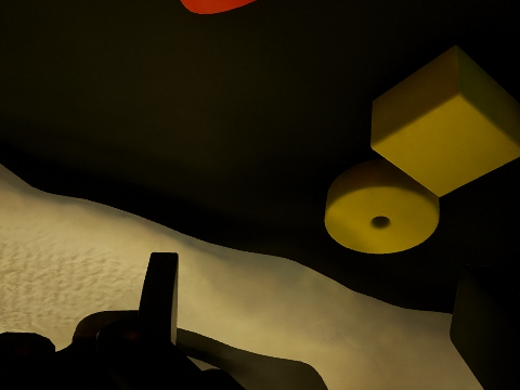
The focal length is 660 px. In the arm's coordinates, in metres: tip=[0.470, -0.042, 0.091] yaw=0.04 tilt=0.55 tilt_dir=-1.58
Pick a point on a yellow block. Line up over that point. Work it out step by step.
Yellow block: at (421, 132)
Spot straight below the gripper: (308, 145)
Offset right in the image ≈ 0.025 m
Offset up in the image ≈ 0.026 m
Image right, in the arm's axes = (cos(yaw), sin(yaw)) = (cos(0.04), sin(0.04)) = (0.999, 0.040)
Image up, in the arm's axes = (-sin(yaw), cos(yaw)) = (-0.040, 0.999)
Move = offset right * image right + offset up * image up = 0.025 * (0.999, 0.040) + 0.026 * (-0.040, 0.999) = (0.024, 0.027) m
New position = tip + move = (0.470, -0.042) + (0.024, 0.027) = (0.494, -0.015) m
Distance to move = sqrt(0.024^2 + 0.027^2) = 0.036 m
Lined up before the move (within 0.02 m)? 0.036 >= 0.02, so no
